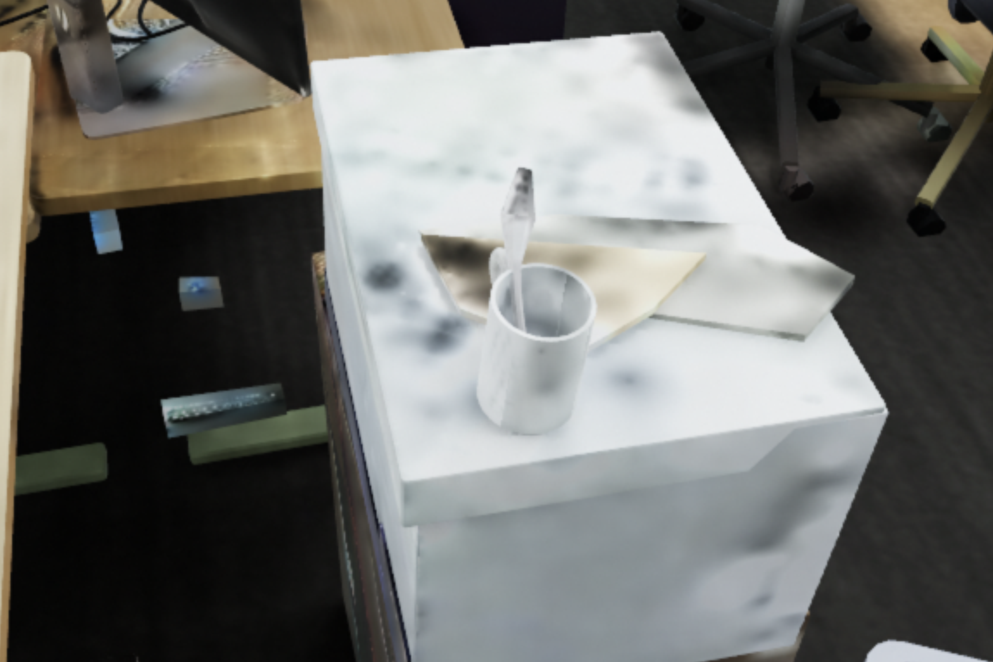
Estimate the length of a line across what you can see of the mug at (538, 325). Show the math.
Actual span ≈ 11.0 cm
Opposite edges: (527, 433), (545, 264)
Span in the image = √((545 − 527)² + (433 − 264)²) = 170 px
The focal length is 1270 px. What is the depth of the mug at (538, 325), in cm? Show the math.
Distance = focal length × actual span / span in the image = 1270 × 11.0 / 170 = 82.2 cm
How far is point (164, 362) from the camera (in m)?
2.204
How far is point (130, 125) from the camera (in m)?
1.439
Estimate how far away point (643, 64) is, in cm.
116.9
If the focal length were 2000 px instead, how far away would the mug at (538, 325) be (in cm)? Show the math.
Distance = focal length × actual span / span in the image = 2000 × 11.0 / 170 = 129.4 cm
